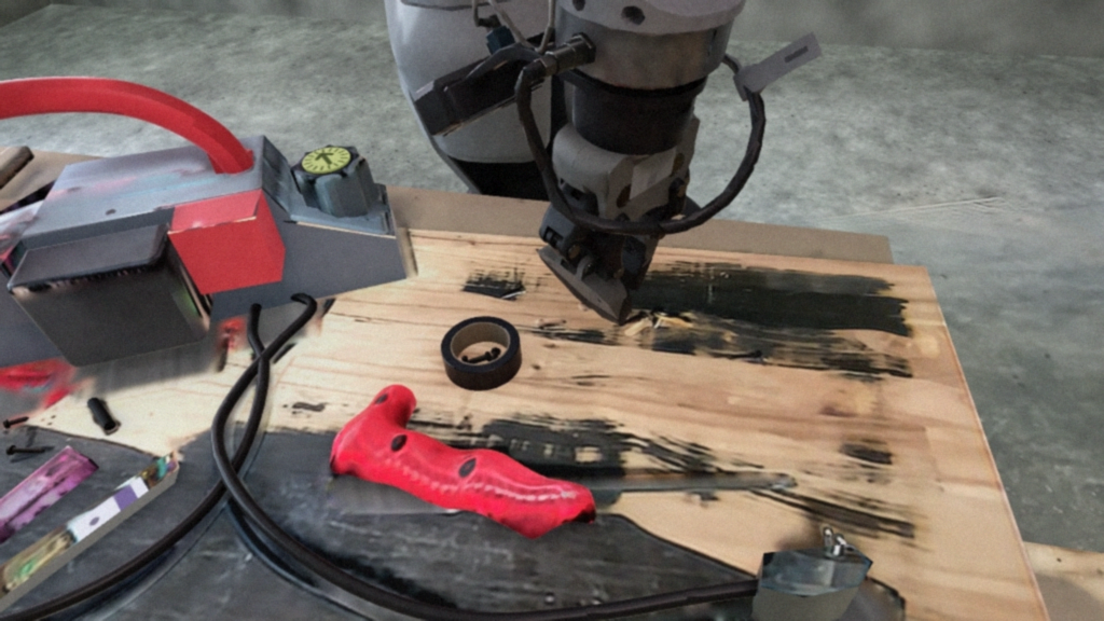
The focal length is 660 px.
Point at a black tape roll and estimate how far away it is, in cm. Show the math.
Position in the image: (506, 337)
Opposite edges: (443, 360), (520, 347)
Span in pixels = sqrt((520 - 443)^2 + (360 - 347)^2) = 78 px
True span ≈ 4.6 cm
Distance = focal length * true span / span in pixels = 660 * 4.6 / 78 = 38.9 cm
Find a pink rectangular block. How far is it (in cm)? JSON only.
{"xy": [24, 499], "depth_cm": 34.1}
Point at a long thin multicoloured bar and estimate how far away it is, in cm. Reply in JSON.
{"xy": [43, 551], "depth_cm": 32.1}
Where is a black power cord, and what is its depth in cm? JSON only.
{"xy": [832, 571], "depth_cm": 27.3}
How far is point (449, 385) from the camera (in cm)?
39.7
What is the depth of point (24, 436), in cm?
38.6
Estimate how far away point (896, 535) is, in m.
0.312
